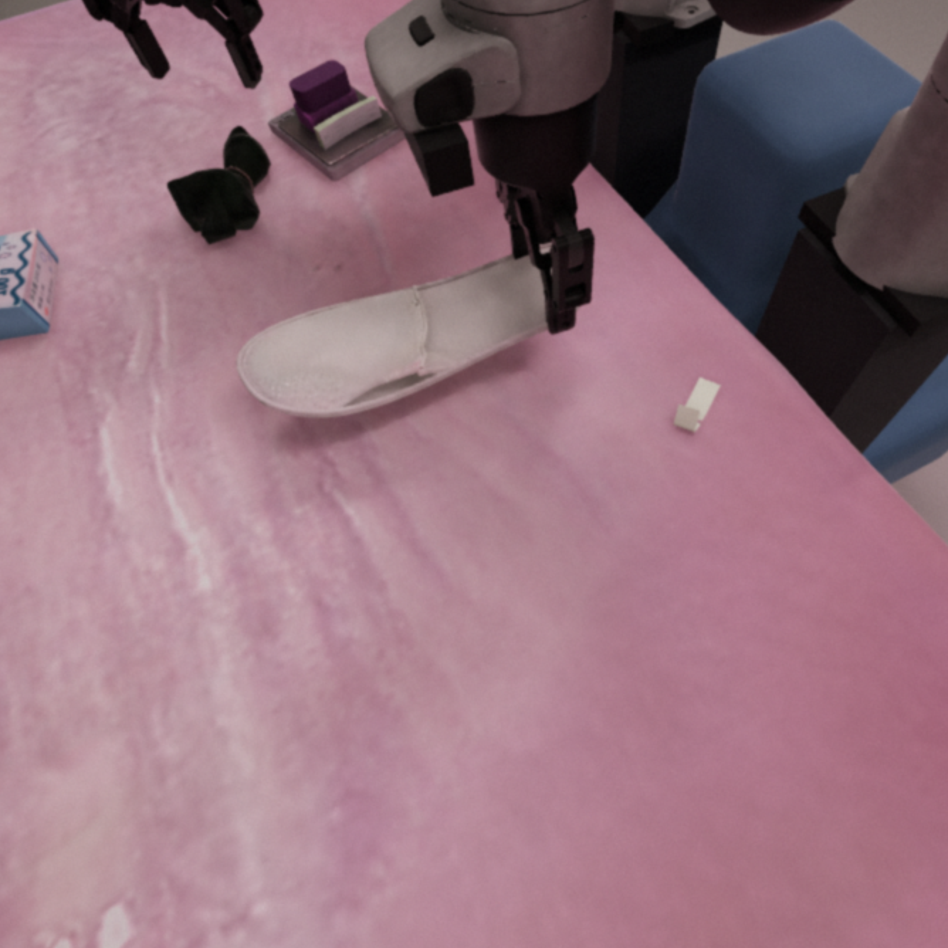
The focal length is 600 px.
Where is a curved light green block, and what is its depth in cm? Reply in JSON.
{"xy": [345, 122], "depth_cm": 63.8}
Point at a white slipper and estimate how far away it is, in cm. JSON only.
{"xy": [335, 359], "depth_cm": 44.2}
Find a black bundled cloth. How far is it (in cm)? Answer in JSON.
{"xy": [219, 209], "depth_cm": 58.5}
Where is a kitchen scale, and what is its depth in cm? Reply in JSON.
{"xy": [287, 125], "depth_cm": 66.0}
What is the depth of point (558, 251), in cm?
37.0
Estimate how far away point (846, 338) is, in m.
0.589
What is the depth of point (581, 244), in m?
0.372
